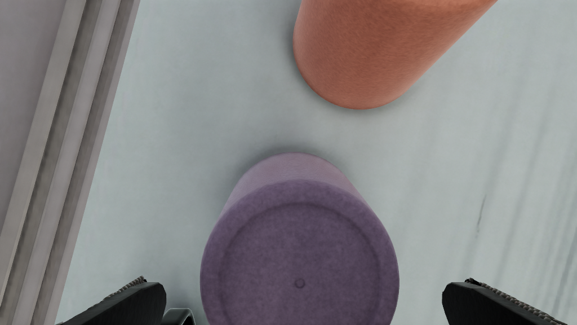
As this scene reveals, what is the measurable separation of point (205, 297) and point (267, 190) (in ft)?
0.119

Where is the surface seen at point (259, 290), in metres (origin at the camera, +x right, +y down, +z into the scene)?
(-0.009, 0.038, 0.111)

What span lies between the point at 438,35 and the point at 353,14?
0.030 meters

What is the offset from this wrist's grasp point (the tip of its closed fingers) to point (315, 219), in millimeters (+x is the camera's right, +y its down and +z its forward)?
(4, -15, 3)

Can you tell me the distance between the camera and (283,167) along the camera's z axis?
0.148 metres

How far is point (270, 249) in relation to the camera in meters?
0.111

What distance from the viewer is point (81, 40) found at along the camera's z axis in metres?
0.285

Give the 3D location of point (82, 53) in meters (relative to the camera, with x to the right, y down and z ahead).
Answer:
(-0.160, -0.085, 0.287)

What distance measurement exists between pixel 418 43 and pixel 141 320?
0.126 m

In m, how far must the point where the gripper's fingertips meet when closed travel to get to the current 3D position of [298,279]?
0.005

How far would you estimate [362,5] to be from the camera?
12.4 centimetres

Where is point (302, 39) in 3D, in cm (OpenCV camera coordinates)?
(0.8, -6.6, 19.9)

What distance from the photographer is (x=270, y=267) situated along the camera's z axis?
0.111 metres

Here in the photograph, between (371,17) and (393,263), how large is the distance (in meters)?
0.081

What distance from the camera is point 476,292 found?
0.095 meters

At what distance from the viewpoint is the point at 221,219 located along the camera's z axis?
0.112 m

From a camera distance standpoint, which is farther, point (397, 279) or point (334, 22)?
point (334, 22)

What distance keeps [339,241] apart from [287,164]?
5.6cm

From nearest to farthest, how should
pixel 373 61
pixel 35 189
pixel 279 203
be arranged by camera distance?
1. pixel 279 203
2. pixel 373 61
3. pixel 35 189

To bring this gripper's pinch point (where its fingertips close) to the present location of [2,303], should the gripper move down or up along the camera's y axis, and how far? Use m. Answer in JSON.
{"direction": "down", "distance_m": 0.074}

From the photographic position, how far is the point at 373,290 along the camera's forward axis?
0.111 meters

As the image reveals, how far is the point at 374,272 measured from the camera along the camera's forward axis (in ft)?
0.363

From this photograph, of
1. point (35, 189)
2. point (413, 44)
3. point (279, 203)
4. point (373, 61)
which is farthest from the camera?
point (35, 189)

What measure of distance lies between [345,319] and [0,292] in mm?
287

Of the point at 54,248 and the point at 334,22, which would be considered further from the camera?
the point at 54,248

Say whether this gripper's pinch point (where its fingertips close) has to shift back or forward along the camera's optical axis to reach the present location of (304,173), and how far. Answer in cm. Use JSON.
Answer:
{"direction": "forward", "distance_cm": 2.1}

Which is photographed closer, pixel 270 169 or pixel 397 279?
pixel 397 279
